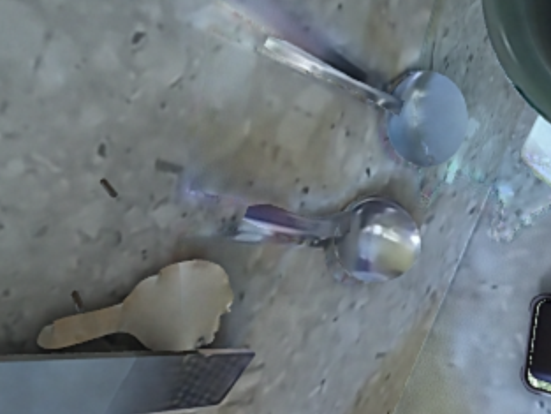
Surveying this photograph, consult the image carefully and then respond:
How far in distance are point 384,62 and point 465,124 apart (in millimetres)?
100

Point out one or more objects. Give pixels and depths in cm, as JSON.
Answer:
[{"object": "hanging grater", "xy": [25, 399], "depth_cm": 26.6}, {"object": "light brown hanging utensil", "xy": [157, 302], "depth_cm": 29.3}, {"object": "hanging steel spoon", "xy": [363, 235], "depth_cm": 39.5}]

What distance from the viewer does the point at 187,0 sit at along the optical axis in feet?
0.835

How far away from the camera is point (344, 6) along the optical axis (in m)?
0.311

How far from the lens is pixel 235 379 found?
33.5 centimetres

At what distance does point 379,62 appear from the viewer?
34.5 cm

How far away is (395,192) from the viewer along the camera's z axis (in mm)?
407

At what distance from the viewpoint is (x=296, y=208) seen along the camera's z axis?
0.346 metres

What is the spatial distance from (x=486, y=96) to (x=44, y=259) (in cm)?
34.3

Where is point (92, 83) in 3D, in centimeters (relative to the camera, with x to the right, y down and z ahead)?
(-7.1, -5.0, 24.3)

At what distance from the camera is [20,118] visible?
0.232m

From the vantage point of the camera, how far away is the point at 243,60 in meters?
0.284

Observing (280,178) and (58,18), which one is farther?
(280,178)

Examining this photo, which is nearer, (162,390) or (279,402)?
(162,390)

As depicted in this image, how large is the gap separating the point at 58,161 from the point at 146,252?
0.064m

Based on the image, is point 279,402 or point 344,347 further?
point 344,347

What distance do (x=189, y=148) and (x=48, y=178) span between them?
6.3cm

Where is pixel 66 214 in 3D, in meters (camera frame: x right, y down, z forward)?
(-0.086, 0.003, 0.257)
